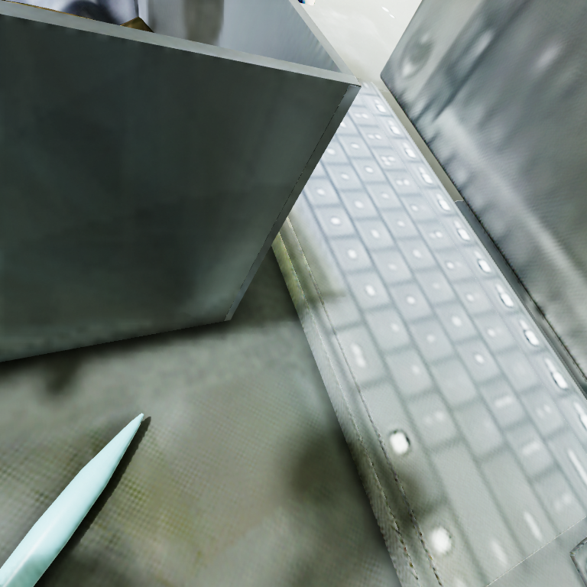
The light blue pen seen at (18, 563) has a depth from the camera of 0.088 m.
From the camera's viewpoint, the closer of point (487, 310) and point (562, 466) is point (562, 466).
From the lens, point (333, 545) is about 0.124 m away.
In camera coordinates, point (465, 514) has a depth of 0.132 m.
